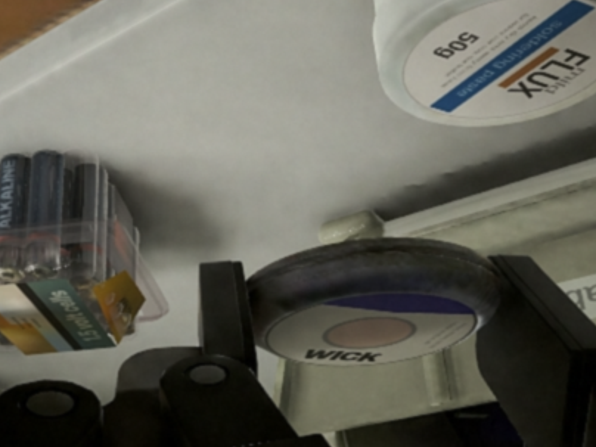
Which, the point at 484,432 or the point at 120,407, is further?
the point at 484,432

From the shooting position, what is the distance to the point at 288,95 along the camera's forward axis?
0.917ft

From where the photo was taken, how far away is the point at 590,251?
0.26 m

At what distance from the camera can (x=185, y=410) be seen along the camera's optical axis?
107 millimetres

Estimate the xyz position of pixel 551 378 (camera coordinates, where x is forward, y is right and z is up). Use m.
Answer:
(0.134, 0.035, -0.021)

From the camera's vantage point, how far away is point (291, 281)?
0.462ft

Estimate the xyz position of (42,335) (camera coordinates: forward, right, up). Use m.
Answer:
(0.316, -0.087, -0.038)

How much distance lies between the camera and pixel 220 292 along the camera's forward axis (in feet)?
0.47

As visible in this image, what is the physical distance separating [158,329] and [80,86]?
19.3 centimetres

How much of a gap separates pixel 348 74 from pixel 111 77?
0.07 m

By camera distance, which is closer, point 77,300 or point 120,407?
point 120,407

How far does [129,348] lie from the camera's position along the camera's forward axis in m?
0.46

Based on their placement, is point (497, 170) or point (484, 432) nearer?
point (497, 170)

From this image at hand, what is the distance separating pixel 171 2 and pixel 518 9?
0.283ft

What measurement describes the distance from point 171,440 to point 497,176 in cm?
24.1

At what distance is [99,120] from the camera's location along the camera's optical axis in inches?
11.15

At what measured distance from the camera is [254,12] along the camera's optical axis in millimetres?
246
